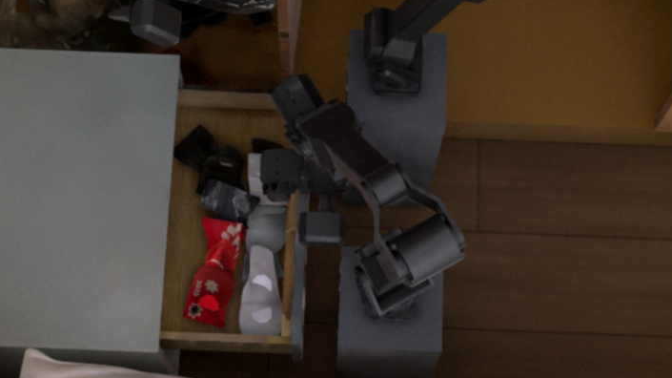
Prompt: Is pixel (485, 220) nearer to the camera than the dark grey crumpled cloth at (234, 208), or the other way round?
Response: The dark grey crumpled cloth at (234, 208)

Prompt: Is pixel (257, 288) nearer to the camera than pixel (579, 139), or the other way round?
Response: Pixel (257, 288)

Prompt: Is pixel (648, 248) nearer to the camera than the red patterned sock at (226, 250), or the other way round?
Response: The red patterned sock at (226, 250)

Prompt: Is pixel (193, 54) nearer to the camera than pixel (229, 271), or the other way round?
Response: Pixel (229, 271)

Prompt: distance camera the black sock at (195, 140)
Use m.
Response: 2.10 metres

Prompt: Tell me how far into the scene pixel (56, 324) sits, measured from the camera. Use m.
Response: 1.90 metres

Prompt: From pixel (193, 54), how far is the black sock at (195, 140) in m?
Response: 0.30 metres

